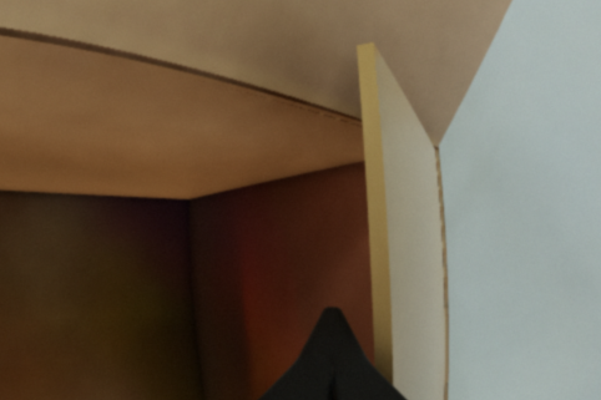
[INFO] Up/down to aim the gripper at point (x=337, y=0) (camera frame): up
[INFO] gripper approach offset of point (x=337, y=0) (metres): 0.057
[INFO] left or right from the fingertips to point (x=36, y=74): left
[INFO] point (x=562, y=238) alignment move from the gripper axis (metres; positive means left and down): (-0.236, 0.098)
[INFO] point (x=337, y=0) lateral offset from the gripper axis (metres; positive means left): -0.002
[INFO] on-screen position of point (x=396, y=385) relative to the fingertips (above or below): below
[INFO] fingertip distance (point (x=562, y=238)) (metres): 0.322
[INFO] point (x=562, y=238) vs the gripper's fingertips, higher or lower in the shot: higher
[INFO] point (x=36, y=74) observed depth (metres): 0.081
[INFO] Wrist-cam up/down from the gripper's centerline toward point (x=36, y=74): up
